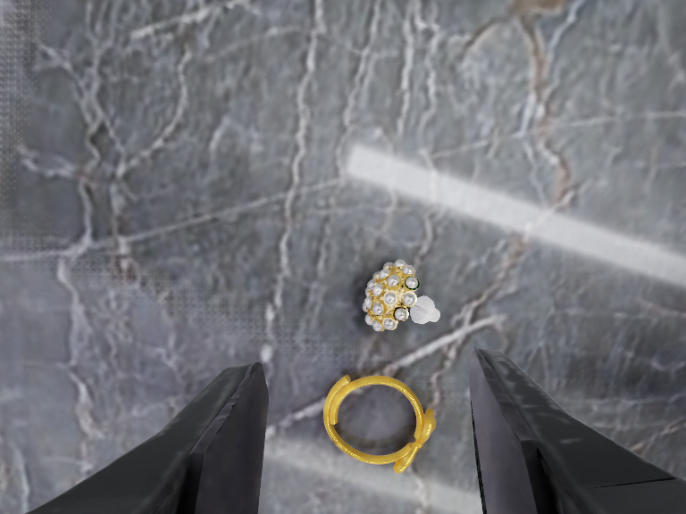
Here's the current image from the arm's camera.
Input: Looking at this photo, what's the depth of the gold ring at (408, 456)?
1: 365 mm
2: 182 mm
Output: 2
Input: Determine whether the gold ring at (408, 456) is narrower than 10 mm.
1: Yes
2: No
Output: 2
